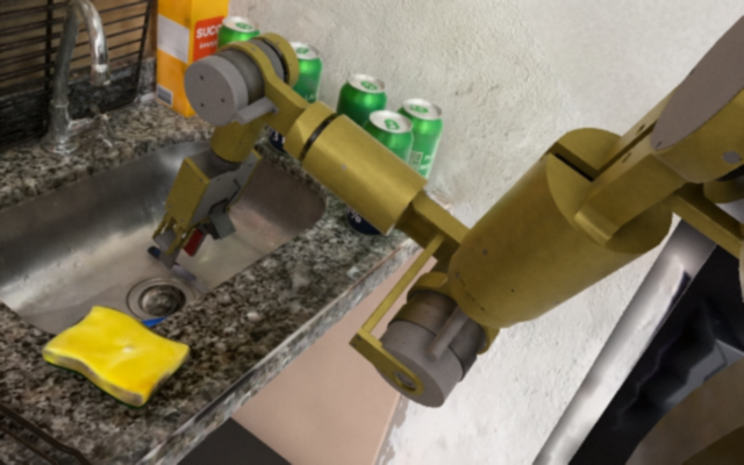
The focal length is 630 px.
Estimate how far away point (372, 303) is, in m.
1.06
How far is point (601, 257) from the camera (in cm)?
35.1
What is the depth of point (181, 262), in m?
0.94
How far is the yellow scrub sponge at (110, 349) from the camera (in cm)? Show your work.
Physical span ≈ 10.5 cm
Endpoints: (70, 327), (166, 381)
Apparent span = √((166 - 70)² + (381 - 327)²) = 110 px
Depth = focal length × physical span / apparent span = 630 × 10.5 / 110 = 60.1 cm
